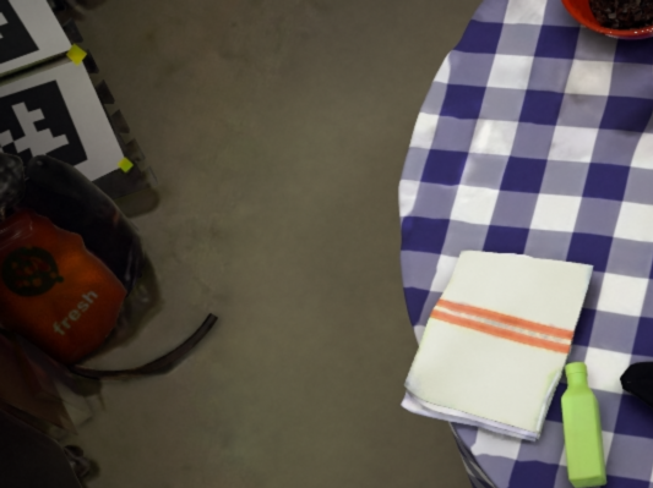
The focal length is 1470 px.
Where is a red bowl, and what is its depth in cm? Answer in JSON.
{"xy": [578, 9], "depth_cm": 159.0}
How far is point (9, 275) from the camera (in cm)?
223.2
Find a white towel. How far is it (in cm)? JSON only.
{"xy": [480, 358], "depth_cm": 146.2}
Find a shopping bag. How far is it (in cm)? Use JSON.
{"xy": [70, 226], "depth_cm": 232.0}
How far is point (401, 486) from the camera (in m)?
2.25
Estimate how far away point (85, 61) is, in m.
2.44
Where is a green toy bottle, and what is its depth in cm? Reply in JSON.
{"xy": [580, 467], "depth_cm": 138.2}
